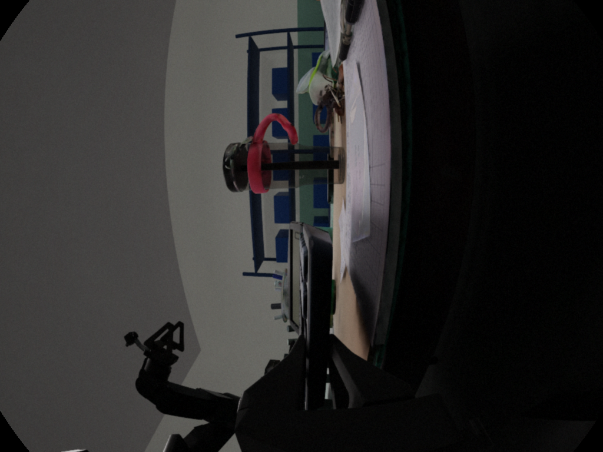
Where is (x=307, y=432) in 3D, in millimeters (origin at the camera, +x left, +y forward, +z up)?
(-2, 54, -61)

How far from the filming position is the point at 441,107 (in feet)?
0.352

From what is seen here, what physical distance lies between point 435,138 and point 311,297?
0.107m

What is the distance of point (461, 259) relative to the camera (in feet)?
0.427

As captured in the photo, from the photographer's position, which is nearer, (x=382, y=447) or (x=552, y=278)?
(x=382, y=447)

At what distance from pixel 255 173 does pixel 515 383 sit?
3.840 ft

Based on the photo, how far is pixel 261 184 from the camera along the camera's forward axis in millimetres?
391

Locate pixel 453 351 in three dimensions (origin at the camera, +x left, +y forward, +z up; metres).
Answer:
(-0.885, 1.093, -0.731)

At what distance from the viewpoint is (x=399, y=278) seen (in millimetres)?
142

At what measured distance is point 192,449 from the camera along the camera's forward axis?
0.393 meters

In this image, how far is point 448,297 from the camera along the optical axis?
137mm

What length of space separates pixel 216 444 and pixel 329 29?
1.088 meters

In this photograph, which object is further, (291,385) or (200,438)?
(200,438)

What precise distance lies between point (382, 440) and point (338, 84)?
403mm

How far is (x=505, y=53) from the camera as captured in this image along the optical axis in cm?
58.0

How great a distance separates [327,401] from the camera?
0.462m

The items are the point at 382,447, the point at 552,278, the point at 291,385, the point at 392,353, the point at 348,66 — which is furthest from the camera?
the point at 552,278
